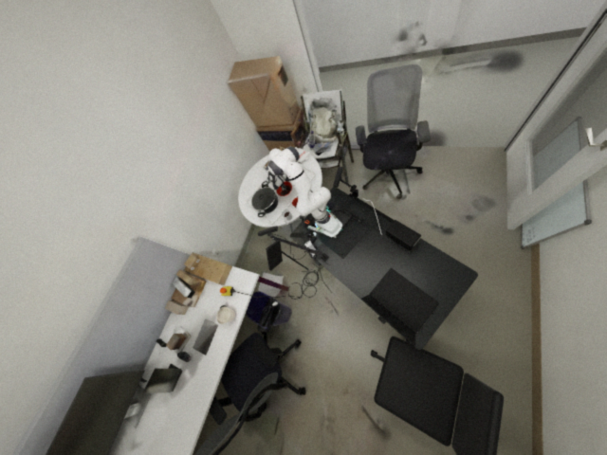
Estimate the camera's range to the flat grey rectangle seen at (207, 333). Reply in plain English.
The camera depth at the flat grey rectangle seen at (207, 333) is 1.70 meters.
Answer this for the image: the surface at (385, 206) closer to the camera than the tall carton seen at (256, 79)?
No
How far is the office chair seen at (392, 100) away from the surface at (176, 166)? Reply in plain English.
Taking depth into account, the office chair seen at (392, 100) and the surface at (176, 166) are 2.01 meters apart.
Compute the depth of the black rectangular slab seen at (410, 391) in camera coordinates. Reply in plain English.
The distance between the camera and the black rectangular slab seen at (410, 391) comes out to 1.39 meters.
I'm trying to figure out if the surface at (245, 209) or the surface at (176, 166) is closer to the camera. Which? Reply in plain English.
In the comparison between the surface at (245, 209) and the surface at (176, 166), the closer to the camera is the surface at (176, 166).
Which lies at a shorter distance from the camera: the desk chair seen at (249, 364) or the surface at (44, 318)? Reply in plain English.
Of the desk chair seen at (249, 364) and the surface at (44, 318), the shallower in depth is the surface at (44, 318).
